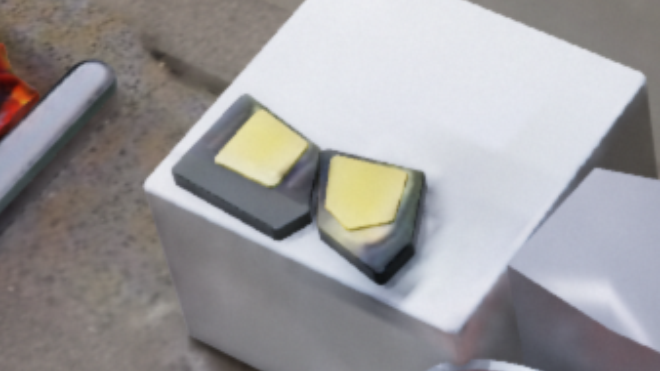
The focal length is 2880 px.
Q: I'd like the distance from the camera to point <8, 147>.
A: 3.79 meters
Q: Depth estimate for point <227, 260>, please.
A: 3.35 meters
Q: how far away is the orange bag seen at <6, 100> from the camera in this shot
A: 3.84 meters
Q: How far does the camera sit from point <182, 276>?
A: 3.46 meters
